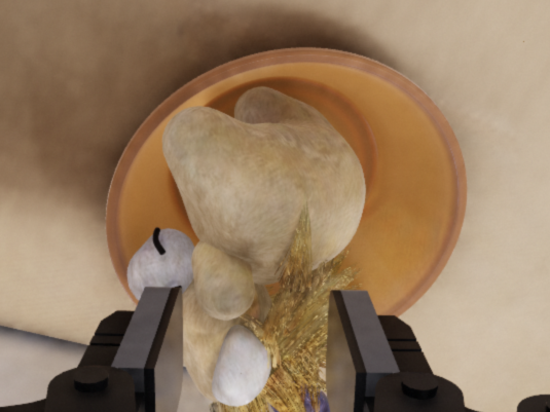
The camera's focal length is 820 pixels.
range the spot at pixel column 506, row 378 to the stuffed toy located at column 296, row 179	138 mm
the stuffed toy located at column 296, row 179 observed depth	152 mm
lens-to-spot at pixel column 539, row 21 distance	193 mm
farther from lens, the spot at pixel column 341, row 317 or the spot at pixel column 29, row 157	the spot at pixel column 29, row 157
